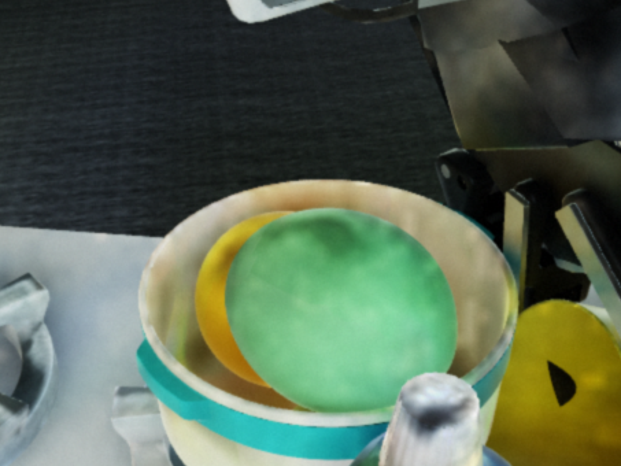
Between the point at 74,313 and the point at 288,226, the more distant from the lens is the point at 74,313.
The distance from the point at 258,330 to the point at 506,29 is 4.2 inches.
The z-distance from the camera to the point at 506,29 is 11.4 inches.
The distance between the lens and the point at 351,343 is 11.1 inches.
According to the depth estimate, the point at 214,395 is 11.8 inches from the camera.
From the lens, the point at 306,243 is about 11.5 inches away.
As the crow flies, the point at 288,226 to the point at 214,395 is 2.1 inches.
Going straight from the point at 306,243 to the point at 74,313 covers 7.9 inches.
